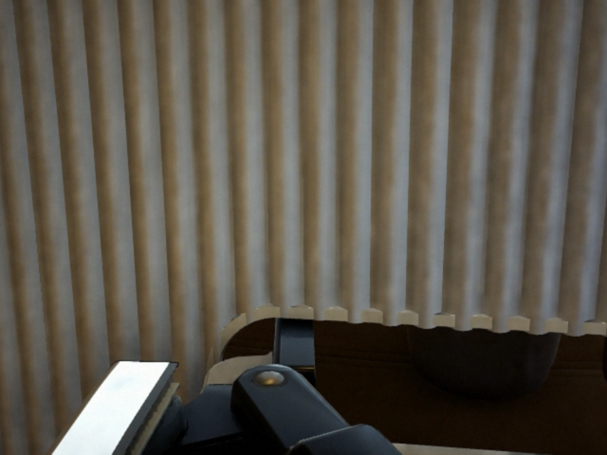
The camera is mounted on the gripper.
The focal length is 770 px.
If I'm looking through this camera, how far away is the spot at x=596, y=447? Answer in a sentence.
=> It's roughly 27.9 centimeters from the lens.
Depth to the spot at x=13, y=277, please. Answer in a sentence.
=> That's 14.8 centimeters.
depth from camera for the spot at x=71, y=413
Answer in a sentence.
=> I'd say 15.3 centimeters.
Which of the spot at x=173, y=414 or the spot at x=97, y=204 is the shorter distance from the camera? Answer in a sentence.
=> It looks like the spot at x=173, y=414 is nearer.
